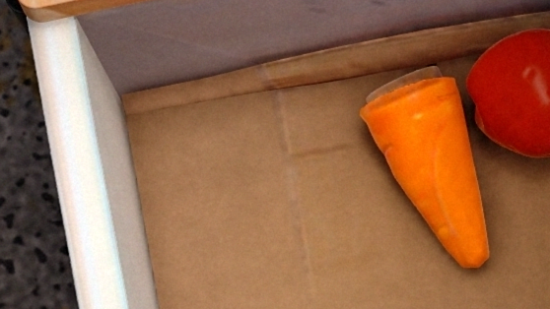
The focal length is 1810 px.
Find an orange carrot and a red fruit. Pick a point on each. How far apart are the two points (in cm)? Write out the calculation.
Orange carrot: pixel (413, 144), depth ≈ 55.8 cm
Red fruit: pixel (548, 102), depth ≈ 55.2 cm
Offset in the image plane ≈ 4.3 cm
Depth offset = 55.8 - 55.2 = 0.6 cm
Straight-line distance = sqrt(offset in the image plane^2 + depth offset^2) = sqrt(4.3^2 + 0.6^2) = 4.3 cm
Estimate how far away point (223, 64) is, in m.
0.58
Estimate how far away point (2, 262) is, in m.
1.03
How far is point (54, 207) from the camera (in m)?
1.03
